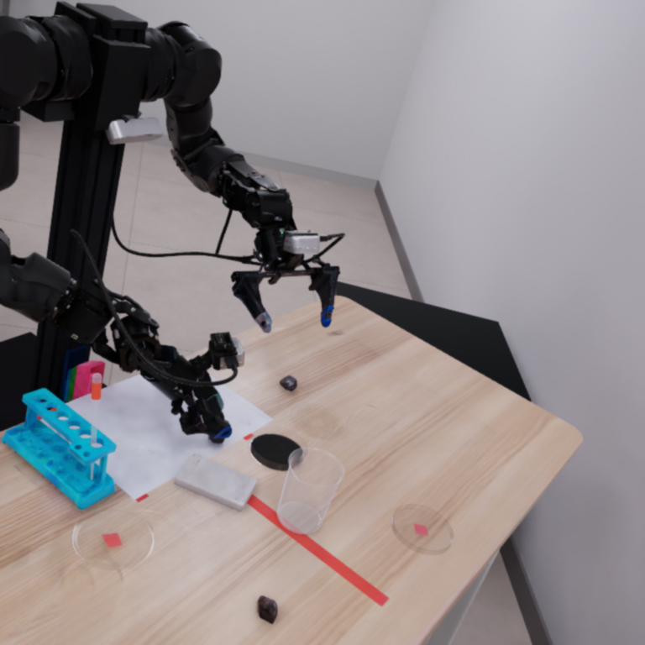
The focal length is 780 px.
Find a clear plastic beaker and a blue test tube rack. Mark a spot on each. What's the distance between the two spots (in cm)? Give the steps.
Clear plastic beaker: pixel (302, 477), depth ~ 108.8 cm
Blue test tube rack: pixel (72, 464), depth ~ 102.7 cm
Offset in the image plane ~ 30.2 cm
Depth offset = 108.8 - 102.7 = 6.1 cm
Straight-line distance = sqrt(offset in the image plane**2 + depth offset**2) = sqrt(30.2**2 + 6.1**2) = 30.8 cm
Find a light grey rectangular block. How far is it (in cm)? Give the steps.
Position in the image: (210, 473)
Edge pixels: (182, 467), (250, 496)
Apparent span = sqrt((250 - 182)**2 + (496 - 467)**2) = 74 px
Physical span ~ 10.3 cm
Distance = focal length * physical span / apparent span = 780 * 10.3 / 74 = 108.6 cm
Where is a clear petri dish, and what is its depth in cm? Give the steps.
Position in the image: (112, 529)
Edge pixels: (70, 537), (153, 537)
Apparent span = 153 - 70 = 83 px
Physical span ~ 10.0 cm
Distance = focal length * physical span / apparent span = 780 * 10.0 / 83 = 94.0 cm
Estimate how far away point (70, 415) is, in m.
1.03
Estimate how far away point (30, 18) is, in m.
0.93
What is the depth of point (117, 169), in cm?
109.1
